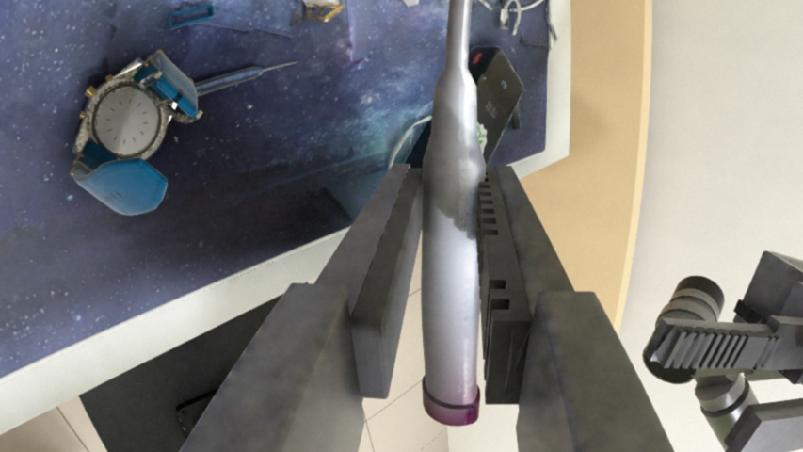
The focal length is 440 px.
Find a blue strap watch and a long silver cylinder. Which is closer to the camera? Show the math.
Blue strap watch: pixel (138, 118), depth ≈ 20.3 cm
Long silver cylinder: pixel (457, 289), depth ≈ 8.8 cm
Comparison: 8.8 < 20.3
Answer: long silver cylinder
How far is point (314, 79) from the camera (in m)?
0.30
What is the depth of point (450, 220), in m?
0.08
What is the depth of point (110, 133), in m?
0.19
